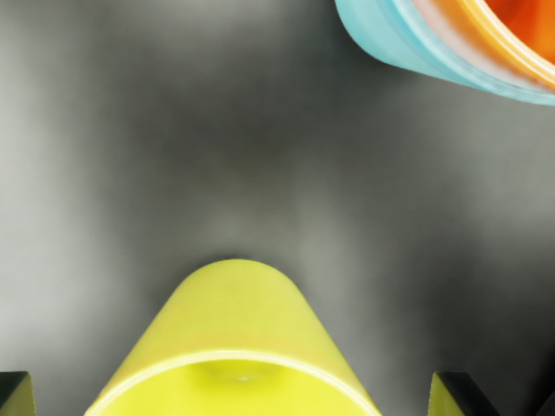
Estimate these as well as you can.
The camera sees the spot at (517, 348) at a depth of 19.4 centimeters.
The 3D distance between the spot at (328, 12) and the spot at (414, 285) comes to 10.7 centimeters.
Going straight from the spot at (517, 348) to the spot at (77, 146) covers 19.2 centimeters.
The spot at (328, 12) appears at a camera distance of 15.6 centimeters.
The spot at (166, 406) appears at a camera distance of 15.5 centimeters.
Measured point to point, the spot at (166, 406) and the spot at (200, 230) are 6.3 centimeters apart.
